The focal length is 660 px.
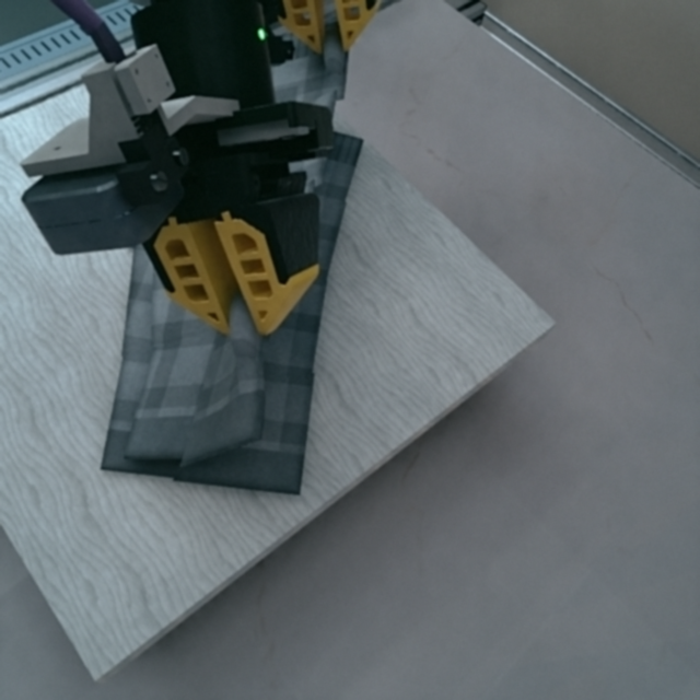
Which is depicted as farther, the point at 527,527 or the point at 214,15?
the point at 527,527

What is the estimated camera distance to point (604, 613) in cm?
47.7

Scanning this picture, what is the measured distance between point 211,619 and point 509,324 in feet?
0.939

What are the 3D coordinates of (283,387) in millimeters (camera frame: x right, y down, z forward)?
(-42, 24, 417)

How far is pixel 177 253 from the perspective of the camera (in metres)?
0.306

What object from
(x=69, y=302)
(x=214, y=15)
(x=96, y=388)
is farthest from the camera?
(x=69, y=302)

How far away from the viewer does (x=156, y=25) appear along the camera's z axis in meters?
0.265

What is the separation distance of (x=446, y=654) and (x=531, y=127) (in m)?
0.535

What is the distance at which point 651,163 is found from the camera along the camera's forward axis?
2.326 ft

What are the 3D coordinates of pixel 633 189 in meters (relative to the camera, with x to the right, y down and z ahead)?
(0.294, -0.166, 0.687)

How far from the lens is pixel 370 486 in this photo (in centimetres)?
50.1

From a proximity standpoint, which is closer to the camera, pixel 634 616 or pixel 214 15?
pixel 214 15

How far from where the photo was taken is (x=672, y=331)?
0.605m

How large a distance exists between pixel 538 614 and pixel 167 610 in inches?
10.41

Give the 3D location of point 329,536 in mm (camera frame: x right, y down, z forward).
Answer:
(-15, 135, 479)

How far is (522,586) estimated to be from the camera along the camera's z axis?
1.570 feet

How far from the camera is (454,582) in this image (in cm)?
47.4

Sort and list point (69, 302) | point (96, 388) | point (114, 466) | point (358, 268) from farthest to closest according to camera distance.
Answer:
point (358, 268), point (69, 302), point (96, 388), point (114, 466)

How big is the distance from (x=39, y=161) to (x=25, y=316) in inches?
8.96

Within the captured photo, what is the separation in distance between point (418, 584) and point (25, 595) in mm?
265

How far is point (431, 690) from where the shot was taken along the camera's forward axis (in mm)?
439

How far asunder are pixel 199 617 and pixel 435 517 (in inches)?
7.13

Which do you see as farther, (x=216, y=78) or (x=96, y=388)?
(x=96, y=388)
